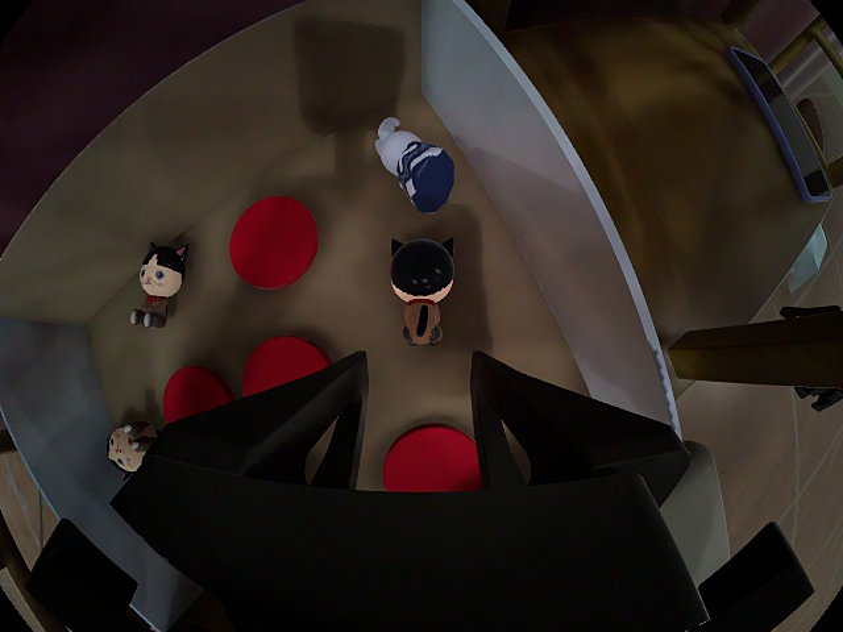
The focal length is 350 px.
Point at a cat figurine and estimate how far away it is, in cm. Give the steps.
Position in the image: (418, 281)
Edge pixels: (422, 239), (422, 343)
Span in the image = 343 - 239 = 104 px
Real span ≈ 4.1 cm
Depth = focal length * real span / span in the image = 350 * 4.1 / 104 = 13.8 cm
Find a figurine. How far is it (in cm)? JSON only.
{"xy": [414, 169], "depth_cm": 12.8}
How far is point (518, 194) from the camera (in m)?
0.131
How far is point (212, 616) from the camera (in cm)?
10.6
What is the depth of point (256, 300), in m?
0.150
